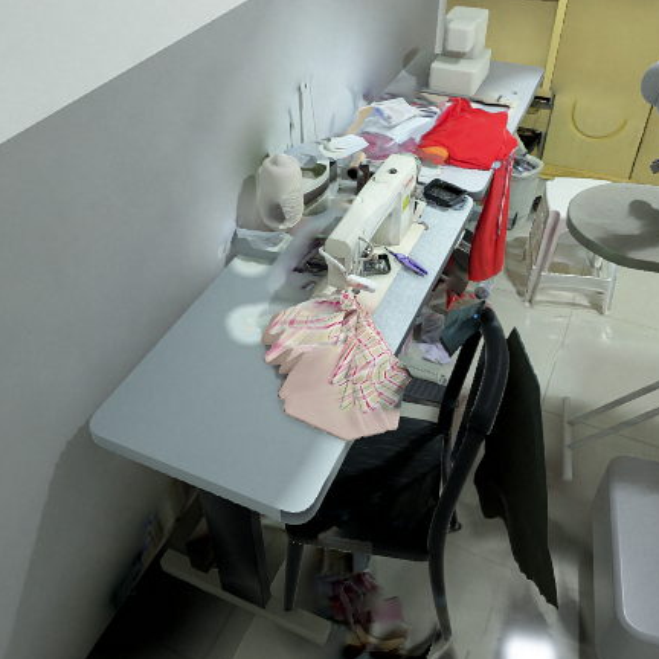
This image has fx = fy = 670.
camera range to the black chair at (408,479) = 1.63 metres
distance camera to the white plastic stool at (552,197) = 2.55 metres
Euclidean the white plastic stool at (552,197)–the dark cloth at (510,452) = 1.45 metres
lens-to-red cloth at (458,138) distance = 2.12 metres
